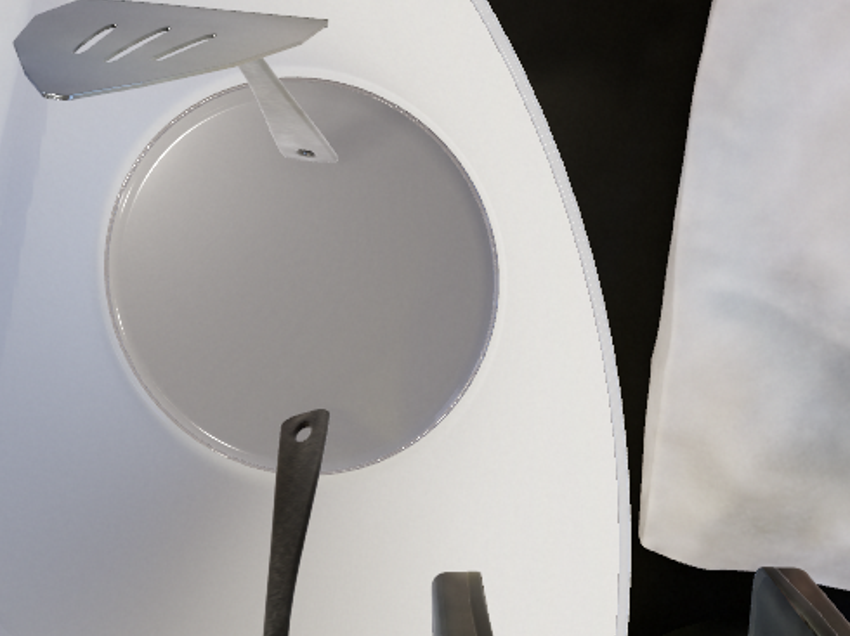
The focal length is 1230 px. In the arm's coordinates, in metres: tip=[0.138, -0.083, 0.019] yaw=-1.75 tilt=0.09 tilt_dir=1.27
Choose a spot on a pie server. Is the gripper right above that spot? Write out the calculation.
Pie server: pixel (91, 68)
Where the gripper would land: (591, 515)
Gap right in the image ≈ -0.087 m
Gap up in the image ≈ 0.077 m
Image right, in the arm's axes = (cos(yaw), sin(yaw)) = (cos(-1.75), sin(-1.75)) = (-0.178, -0.984)
Image up, in the arm's axes = (-sin(yaw), cos(yaw)) = (0.984, -0.178)
Move = gap right * image right + gap up * image up = -0.087 * (-0.178, -0.984) + 0.077 * (0.984, -0.178) = (0.091, 0.072) m
Target = tip + move = (0.138, -0.083) + (0.091, 0.072) = (0.229, -0.011) m
Distance to move = sqrt(0.091^2 + 0.072^2) = 0.116 m
Lined up (within 0.02 m)? 0.116 >= 0.02, so no
